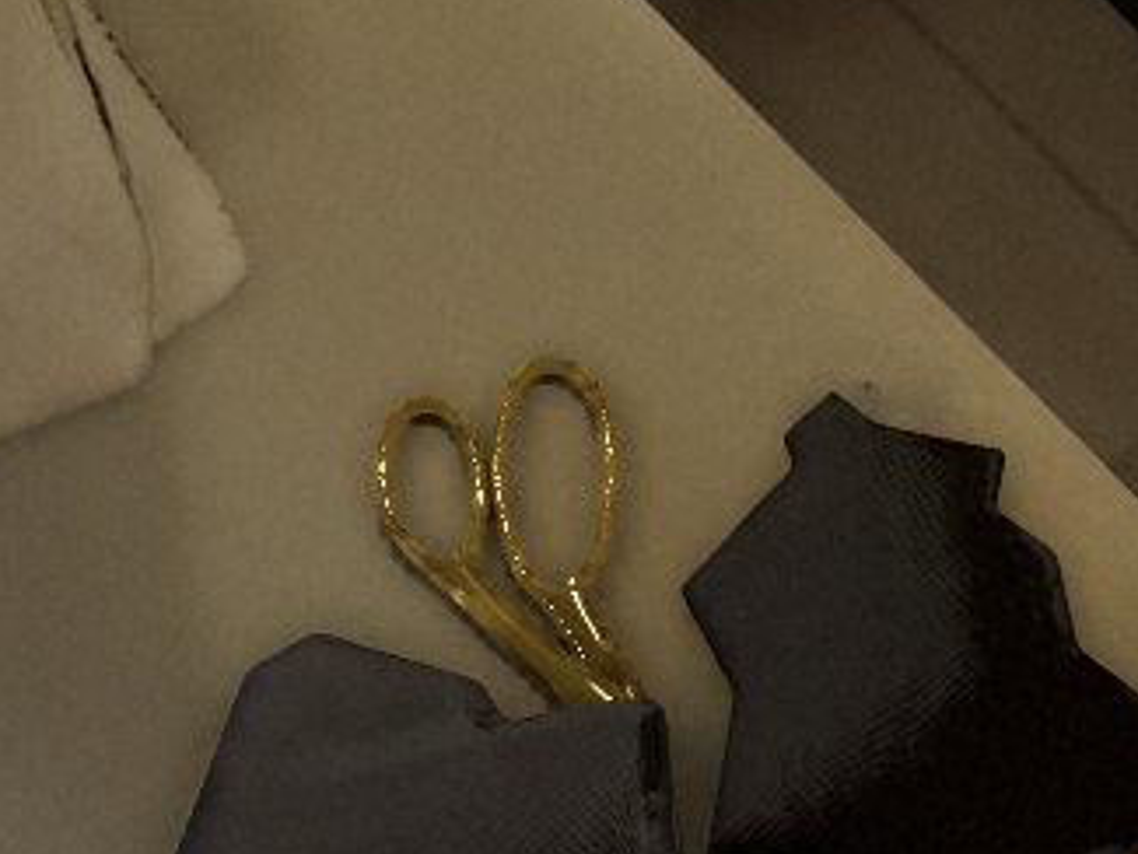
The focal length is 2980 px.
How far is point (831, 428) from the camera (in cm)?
73.9
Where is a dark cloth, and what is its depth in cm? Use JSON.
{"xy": [912, 614], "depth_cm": 73.0}
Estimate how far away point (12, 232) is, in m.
0.746
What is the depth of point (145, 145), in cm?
75.7
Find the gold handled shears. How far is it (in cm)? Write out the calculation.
Pixel: (597, 670)
Edge pixels: (399, 548), (612, 526)
Size in pixels = √((612 − 399)² + (548 − 526)²) = 214 px
Real size ≈ 5.2 cm
Distance from the camera = focal length × real size ÷ size in pixels = 2980 × 5.2 ÷ 214 = 72.4 cm
